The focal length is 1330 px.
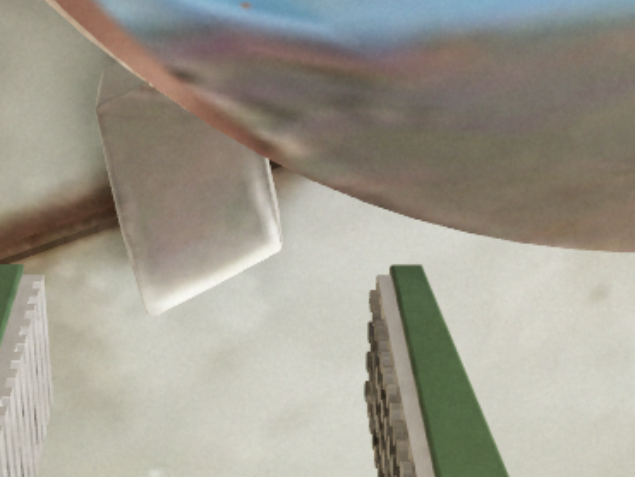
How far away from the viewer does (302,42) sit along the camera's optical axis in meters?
0.142

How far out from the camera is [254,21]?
142 mm

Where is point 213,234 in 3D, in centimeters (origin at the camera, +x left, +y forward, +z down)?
(1.9, 24.5, -0.1)

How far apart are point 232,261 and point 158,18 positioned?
107mm

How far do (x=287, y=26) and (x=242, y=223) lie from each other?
107 millimetres

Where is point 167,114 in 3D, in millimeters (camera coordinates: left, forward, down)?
(26, 230, -22)

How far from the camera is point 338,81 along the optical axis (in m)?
0.147

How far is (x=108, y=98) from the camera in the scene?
0.751ft

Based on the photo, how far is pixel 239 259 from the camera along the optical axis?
0.248 m

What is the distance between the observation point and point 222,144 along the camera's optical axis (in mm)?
236

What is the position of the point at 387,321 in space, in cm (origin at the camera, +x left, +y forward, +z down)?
(-0.9, 18.0, 1.1)

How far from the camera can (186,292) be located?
0.249 metres

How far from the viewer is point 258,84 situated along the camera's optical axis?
151 millimetres

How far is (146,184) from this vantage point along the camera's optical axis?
0.236 m
